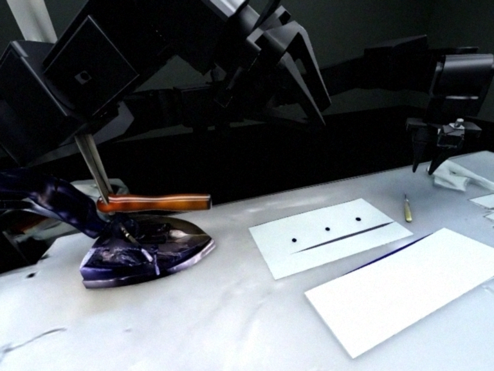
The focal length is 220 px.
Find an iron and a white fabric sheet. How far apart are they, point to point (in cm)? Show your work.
Iron: pixel (161, 247), depth ≈ 39.3 cm
White fabric sheet: pixel (345, 238), depth ≈ 43.7 cm
Difference across the image ≈ 34.5 cm
Depth difference = 43.7 − 39.3 = 4.4 cm
Total distance = √(difference across the image² + depth difference²) = √(34.5² + 4.4²) = 34.8 cm
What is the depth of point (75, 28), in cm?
22.5
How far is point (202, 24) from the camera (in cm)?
17.6
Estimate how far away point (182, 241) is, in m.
0.41
